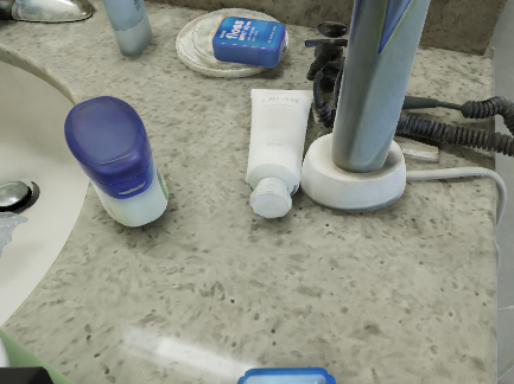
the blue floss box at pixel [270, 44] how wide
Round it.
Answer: 5 centimetres, roughly.
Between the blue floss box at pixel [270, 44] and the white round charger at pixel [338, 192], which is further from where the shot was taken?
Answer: That would be the blue floss box.
